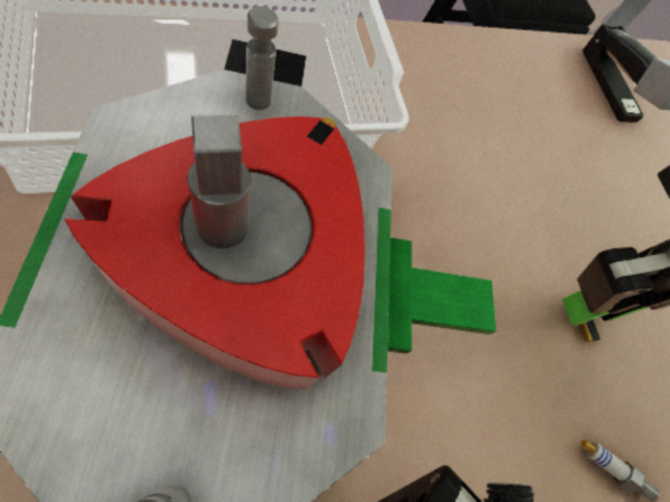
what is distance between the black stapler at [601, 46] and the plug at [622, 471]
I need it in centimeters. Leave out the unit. 45.9
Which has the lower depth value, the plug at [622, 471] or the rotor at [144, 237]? rotor
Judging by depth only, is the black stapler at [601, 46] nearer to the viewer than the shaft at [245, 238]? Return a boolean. false
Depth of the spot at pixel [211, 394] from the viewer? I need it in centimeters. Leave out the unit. 11.9
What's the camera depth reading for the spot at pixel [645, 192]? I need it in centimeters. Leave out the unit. 44.2
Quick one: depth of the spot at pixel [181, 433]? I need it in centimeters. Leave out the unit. 11.4
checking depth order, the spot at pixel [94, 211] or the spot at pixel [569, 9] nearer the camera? spot at pixel [94, 211]
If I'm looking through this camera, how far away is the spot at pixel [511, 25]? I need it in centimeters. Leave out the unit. 117.2
